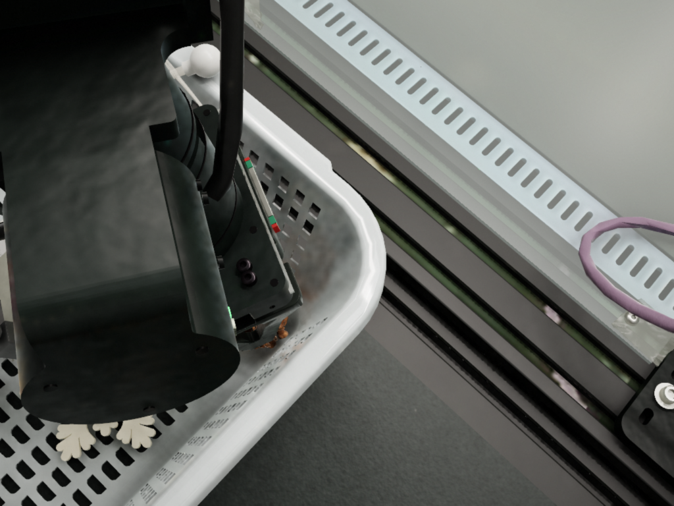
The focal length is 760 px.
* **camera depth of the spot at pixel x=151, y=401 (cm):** 21.7
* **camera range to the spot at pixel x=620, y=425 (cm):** 42.5
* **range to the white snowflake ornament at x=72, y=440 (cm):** 39.4
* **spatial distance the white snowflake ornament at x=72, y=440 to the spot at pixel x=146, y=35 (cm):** 26.0
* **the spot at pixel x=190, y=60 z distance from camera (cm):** 36.7
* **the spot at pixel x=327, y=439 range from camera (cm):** 41.6
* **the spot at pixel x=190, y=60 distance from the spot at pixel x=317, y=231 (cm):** 10.3
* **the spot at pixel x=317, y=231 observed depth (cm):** 38.0
